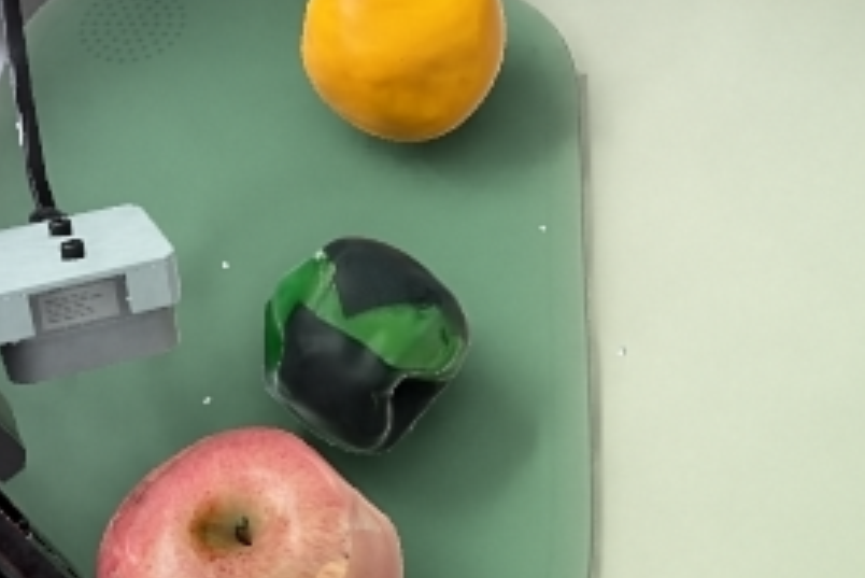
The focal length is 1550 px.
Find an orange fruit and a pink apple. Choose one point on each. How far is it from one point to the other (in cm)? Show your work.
Orange fruit: at (363, 79), depth ≈ 48.4 cm
Pink apple: at (301, 563), depth ≈ 36.2 cm
Gap in the image plane ≈ 12.5 cm
Depth gap = 48.4 − 36.2 = 12.2 cm
Distance = √(gap in the image plane² + depth gap²) = √(12.5² + 12.2²) = 17.5 cm
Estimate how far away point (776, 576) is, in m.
0.43
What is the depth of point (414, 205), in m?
0.50
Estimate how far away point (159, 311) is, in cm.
36.7
